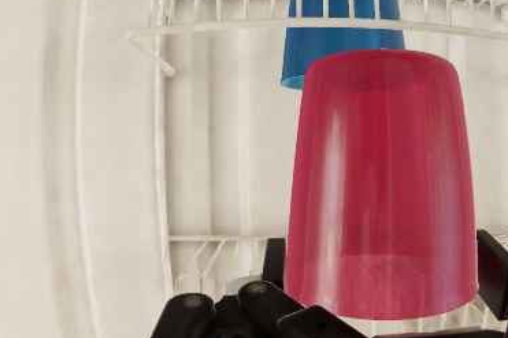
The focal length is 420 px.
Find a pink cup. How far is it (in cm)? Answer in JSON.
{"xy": [353, 244], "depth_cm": 12.5}
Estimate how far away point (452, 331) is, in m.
0.100
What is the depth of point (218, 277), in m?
0.339
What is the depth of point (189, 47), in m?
0.298
